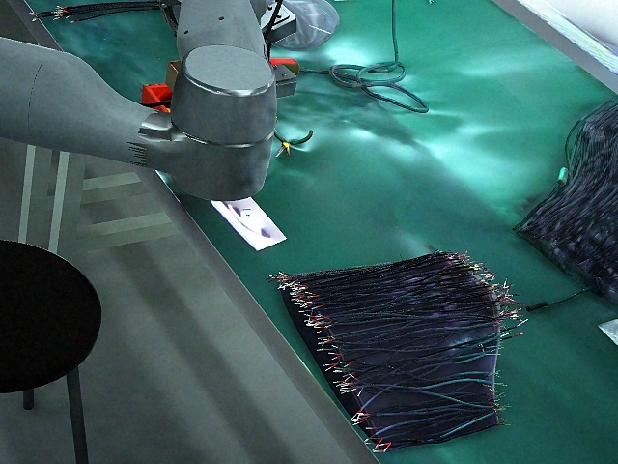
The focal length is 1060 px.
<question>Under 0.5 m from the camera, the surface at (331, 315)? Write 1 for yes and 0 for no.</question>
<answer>0</answer>
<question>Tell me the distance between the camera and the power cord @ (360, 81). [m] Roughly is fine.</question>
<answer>1.9 m, roughly.</answer>
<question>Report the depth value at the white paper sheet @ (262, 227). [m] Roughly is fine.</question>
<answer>I'd say 1.5 m.</answer>
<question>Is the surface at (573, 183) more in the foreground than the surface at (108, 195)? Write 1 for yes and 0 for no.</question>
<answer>1</answer>
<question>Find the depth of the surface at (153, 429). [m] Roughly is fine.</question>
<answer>Approximately 2.2 m.</answer>
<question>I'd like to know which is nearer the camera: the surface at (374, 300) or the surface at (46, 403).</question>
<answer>That would be the surface at (374, 300).</answer>
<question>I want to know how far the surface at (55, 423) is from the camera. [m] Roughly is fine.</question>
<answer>The surface at (55, 423) sits about 2.1 m away.</answer>
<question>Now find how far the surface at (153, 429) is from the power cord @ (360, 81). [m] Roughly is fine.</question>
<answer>The distance is about 0.8 m.</answer>
